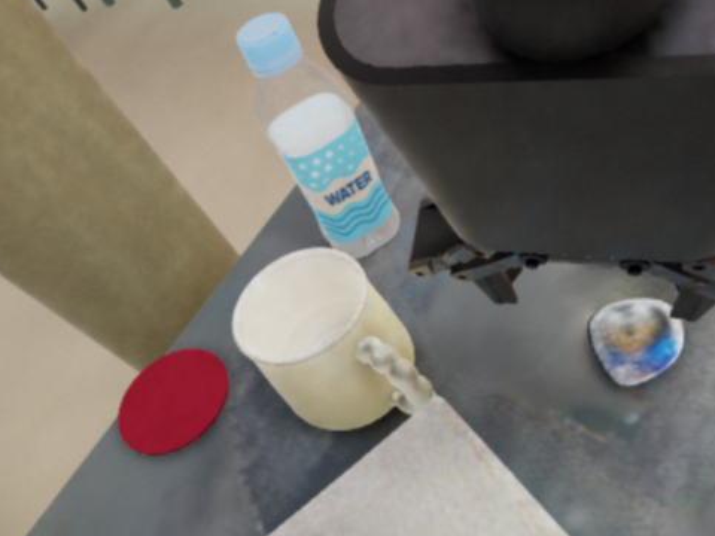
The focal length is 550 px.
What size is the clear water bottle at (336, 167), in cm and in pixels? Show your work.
Physical span ≈ 13.7 cm
Endpoints: (281, 73), (382, 243)
Span in the image = √((382 - 281)² + (243 - 73)²) = 198 px
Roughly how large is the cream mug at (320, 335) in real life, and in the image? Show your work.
Physical span ≈ 11.2 cm
Endpoints: (269, 265), (379, 417)
Span in the image = √((379 - 269)² + (417 - 265)²) = 188 px
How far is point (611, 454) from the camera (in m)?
0.31
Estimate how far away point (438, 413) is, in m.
0.26
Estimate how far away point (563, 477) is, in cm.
30.6
